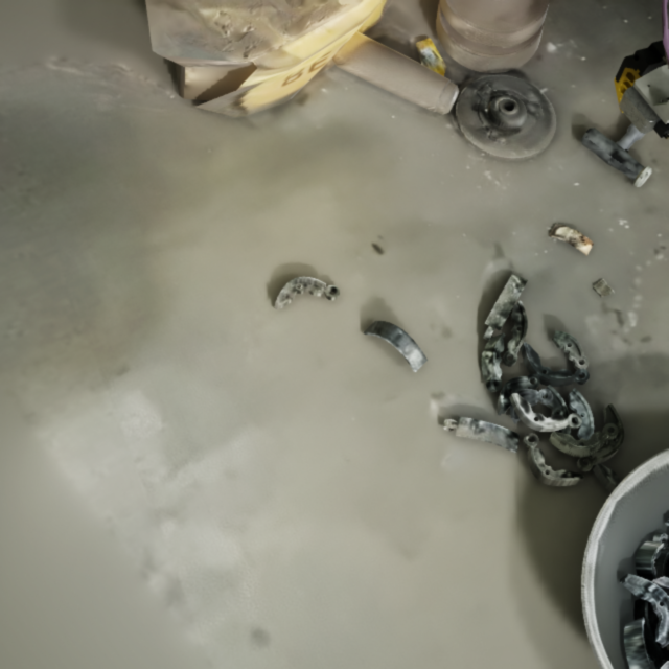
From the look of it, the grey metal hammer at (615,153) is 1.90 metres from the camera.
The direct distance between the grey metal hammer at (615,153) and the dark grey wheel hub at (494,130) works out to 0.15 metres.
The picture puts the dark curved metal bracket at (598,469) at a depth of 1.76 metres.
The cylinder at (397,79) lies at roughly 1.90 metres from the camera.
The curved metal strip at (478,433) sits 1.76 metres from the camera.
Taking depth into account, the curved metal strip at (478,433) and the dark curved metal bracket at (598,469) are 0.14 metres apart.
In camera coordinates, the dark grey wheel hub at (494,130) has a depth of 1.91 metres.
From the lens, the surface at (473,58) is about 1.92 metres away.
